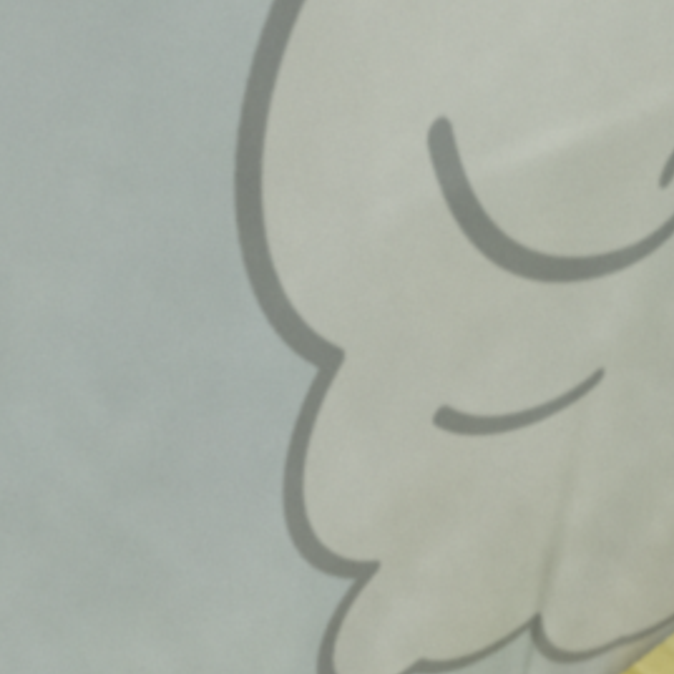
Give me the range from the camera to the spot at [647, 184]. (in cm)
Answer:
About 28.9 cm
How far away does the spot at [220, 541] sit from the point where this was shot, in cm?
Answer:
About 24.1 cm
Please tell me the depth of the spot at [96, 431] as seen from the camera. (in cm)
Answer:
About 19.8 cm
Tell me the distance between the camera and the spot at [179, 579]. (in cm)
Answer:
About 23.8 cm
Where along the depth axis is the spot at [169, 26], counting from the camera, in cm?
Answer:
About 16.7 cm
Tell me the distance from the viewpoint to the spot at [461, 355]. (in cm)
Answer:
About 27.0 cm
Is distance camera to the spot at [496, 192] smaller than 10 cm? (yes/no)
Answer:
No
